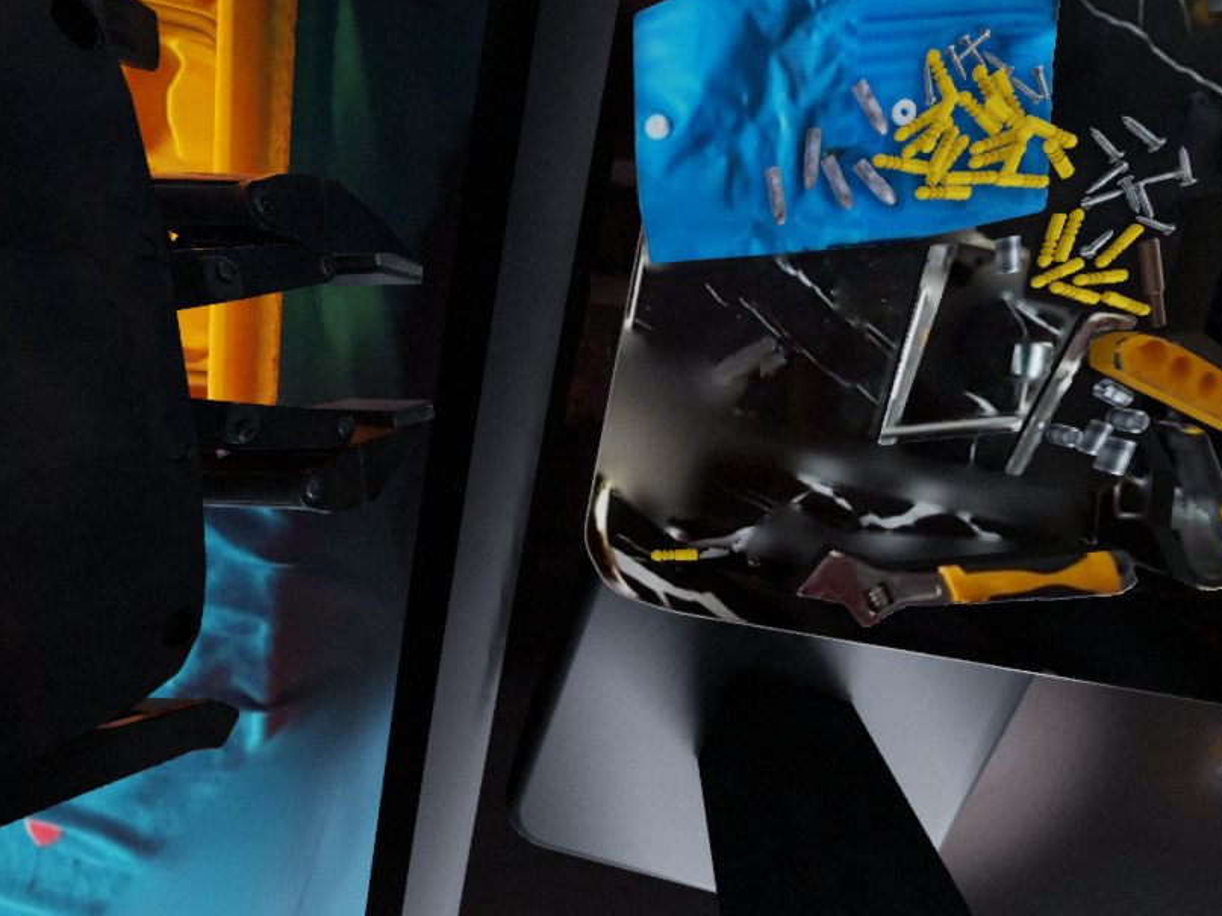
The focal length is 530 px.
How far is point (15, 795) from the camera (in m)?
0.063
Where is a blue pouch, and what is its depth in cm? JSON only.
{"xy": [760, 43], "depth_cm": 22.0}
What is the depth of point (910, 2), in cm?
21.9
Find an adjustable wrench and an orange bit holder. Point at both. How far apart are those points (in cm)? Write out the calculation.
Adjustable wrench: at (830, 573), depth ≈ 26.2 cm
Orange bit holder: at (1116, 355), depth ≈ 24.4 cm
Difference in the image plane ≈ 16.3 cm
Depth difference = 26.2 − 24.4 = 1.8 cm
Distance = √(difference in the image plane² + depth difference²) = √(16.3² + 1.8²) = 16.4 cm
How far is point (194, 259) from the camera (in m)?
0.080
